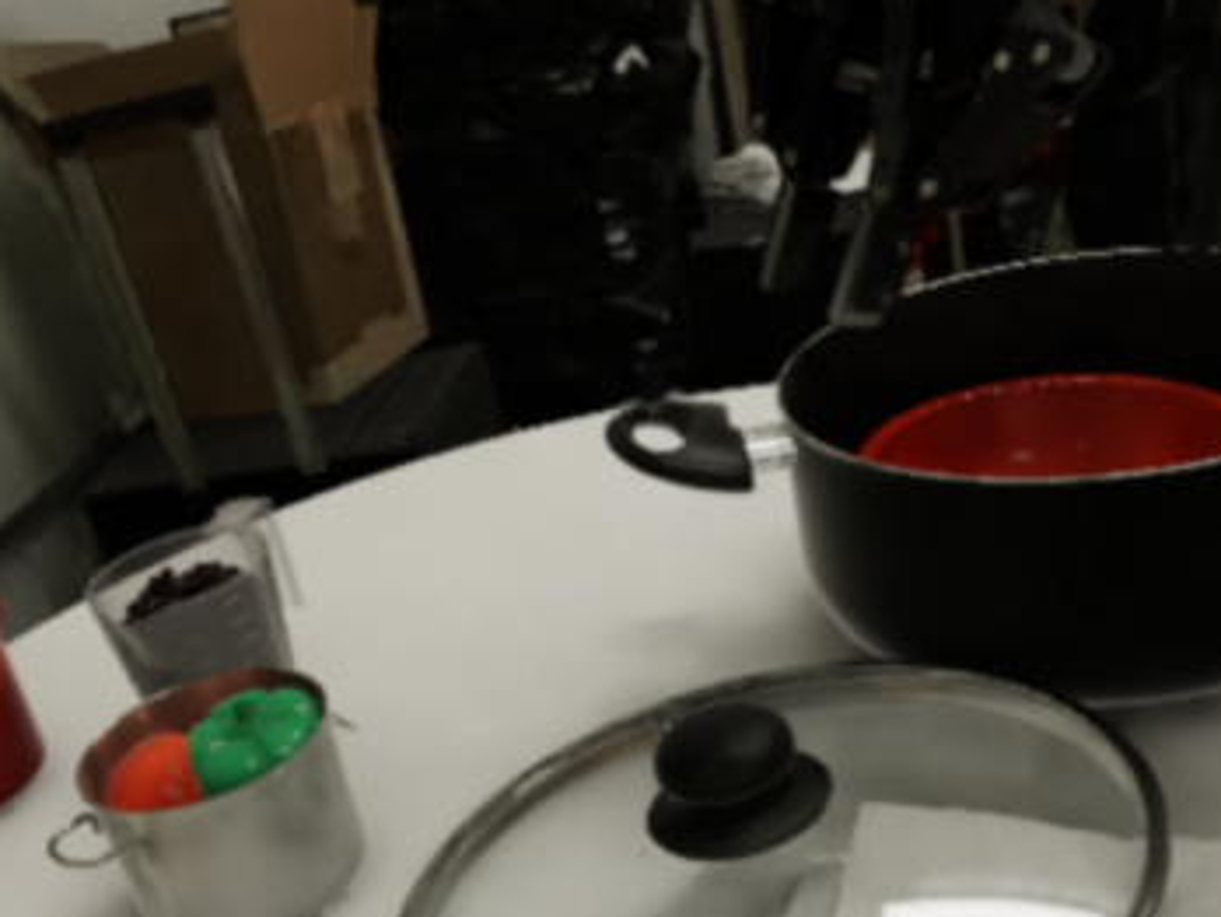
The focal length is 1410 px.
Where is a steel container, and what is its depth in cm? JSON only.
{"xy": [194, 866], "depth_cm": 48.8}
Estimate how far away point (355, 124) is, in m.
1.67
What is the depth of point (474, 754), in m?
0.59
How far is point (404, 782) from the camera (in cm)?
58.3
